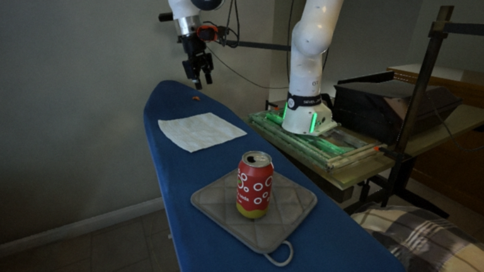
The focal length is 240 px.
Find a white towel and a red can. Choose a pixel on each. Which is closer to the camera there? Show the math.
White towel: at (183, 131), depth ≈ 80.3 cm
Red can: at (250, 167), depth ≈ 42.0 cm
Comparison: 42.0 < 80.3
Closer to the camera: red can
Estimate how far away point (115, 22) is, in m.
1.197
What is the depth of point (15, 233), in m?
1.372
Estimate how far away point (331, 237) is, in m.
0.451
